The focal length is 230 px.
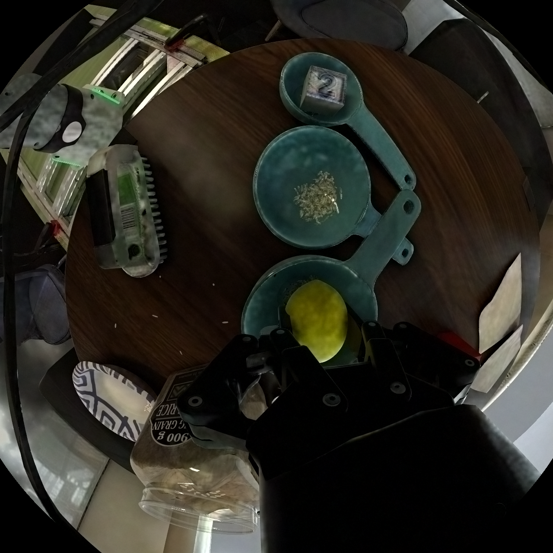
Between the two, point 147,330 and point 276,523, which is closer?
point 276,523

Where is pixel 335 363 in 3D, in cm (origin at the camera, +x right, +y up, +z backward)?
(4.5, -6.7, -16.1)

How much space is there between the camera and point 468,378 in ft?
0.232

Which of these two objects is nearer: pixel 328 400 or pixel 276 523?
pixel 276 523

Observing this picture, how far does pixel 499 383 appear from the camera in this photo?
0.276m

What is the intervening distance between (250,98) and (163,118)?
0.252ft

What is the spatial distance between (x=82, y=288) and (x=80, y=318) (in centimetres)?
4.3

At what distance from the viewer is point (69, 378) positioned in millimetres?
766

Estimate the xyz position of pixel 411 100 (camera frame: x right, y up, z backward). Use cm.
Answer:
(12.9, 17.0, -14.5)

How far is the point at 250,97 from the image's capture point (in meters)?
0.147

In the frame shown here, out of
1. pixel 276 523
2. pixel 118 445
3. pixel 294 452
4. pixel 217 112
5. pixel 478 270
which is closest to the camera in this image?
pixel 276 523

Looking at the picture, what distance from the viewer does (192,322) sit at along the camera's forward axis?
20.2 cm

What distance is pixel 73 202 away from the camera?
37.9cm

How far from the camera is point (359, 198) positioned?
0.154 m

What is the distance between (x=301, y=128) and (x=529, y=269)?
41.1cm

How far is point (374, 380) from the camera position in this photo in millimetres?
81

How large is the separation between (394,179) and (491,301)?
22.1 cm
